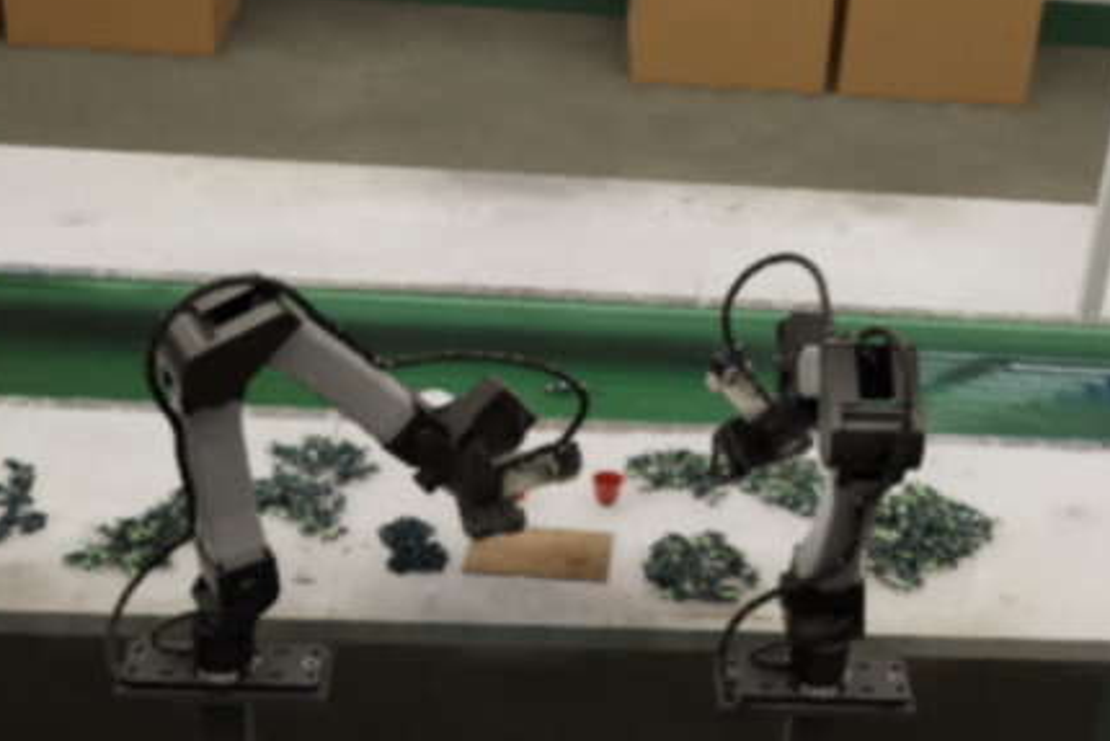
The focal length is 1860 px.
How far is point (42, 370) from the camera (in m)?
2.422
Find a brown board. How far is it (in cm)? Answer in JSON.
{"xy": [504, 558], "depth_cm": 214.6}
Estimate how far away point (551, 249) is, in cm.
286.0
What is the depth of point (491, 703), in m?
3.038
